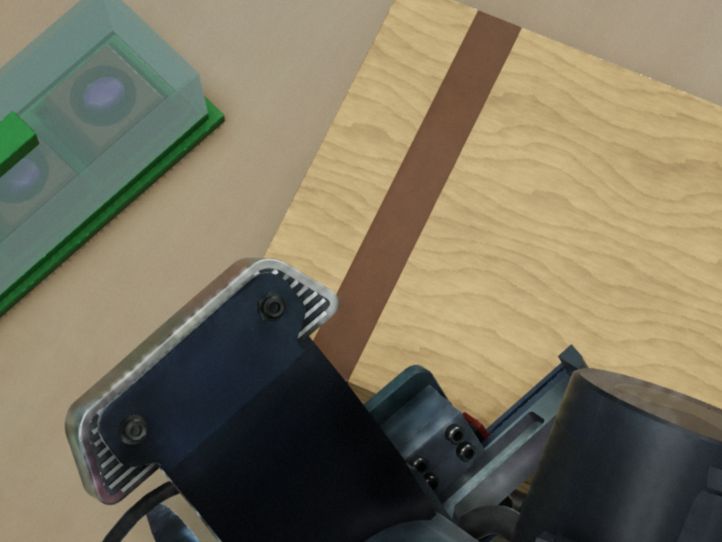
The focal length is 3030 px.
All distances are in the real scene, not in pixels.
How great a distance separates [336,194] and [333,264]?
0.025 metres

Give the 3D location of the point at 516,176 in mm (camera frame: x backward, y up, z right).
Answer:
(-982, 30, 50)

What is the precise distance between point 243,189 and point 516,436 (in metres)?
0.256

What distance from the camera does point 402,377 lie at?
82.2 centimetres

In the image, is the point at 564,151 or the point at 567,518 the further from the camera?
the point at 564,151

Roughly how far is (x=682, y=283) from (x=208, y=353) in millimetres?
253

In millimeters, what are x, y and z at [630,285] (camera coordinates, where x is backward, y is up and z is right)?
(-967, -5, 86)

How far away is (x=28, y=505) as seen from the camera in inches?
40.11

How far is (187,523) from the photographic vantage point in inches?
39.92

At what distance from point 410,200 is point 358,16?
121 mm

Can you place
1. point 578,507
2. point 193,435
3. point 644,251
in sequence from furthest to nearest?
1. point 644,251
2. point 193,435
3. point 578,507

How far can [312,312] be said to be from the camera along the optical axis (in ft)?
2.520

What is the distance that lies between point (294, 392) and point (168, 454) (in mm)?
36

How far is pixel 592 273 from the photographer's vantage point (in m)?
0.969

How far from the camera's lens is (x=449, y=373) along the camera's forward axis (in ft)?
3.145

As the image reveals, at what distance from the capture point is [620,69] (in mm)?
995

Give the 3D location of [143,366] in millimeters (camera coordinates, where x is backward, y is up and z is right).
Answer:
(-759, -24, -54)

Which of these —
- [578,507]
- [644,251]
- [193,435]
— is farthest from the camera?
[644,251]

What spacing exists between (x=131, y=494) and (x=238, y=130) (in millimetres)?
137

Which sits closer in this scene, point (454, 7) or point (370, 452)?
point (370, 452)

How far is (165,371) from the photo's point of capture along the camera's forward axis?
75.3cm

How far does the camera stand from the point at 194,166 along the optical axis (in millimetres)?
1062
